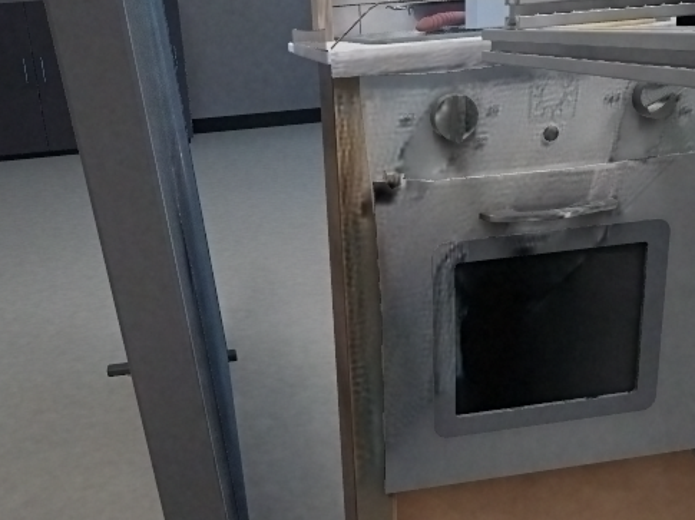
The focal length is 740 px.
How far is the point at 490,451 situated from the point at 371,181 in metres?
0.303

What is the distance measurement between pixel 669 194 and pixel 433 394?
0.283 metres

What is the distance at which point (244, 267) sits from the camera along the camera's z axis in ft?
7.213

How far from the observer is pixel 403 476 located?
0.731 meters

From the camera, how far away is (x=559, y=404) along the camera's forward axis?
0.741 meters

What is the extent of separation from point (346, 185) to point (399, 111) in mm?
77

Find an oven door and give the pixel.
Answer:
(616,277)

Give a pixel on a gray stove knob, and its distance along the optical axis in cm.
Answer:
(453,111), 61.3 cm

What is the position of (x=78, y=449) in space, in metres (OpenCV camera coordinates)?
(-0.482, 0.339, 1.286)

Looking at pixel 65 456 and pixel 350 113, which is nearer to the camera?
pixel 350 113

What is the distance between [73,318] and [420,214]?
145.7 centimetres

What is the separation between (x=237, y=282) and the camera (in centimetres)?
207.0

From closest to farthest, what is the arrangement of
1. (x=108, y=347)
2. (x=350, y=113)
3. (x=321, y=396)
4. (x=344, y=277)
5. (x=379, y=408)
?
(x=350, y=113)
(x=344, y=277)
(x=379, y=408)
(x=321, y=396)
(x=108, y=347)

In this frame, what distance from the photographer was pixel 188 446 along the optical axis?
0.506 m

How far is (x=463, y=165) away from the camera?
64.9 centimetres

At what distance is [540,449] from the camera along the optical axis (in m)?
0.754

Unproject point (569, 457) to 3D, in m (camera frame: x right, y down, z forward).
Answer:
(0.222, 0.199, 0.765)

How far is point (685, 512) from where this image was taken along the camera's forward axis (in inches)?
35.15

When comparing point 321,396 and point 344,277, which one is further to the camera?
point 321,396
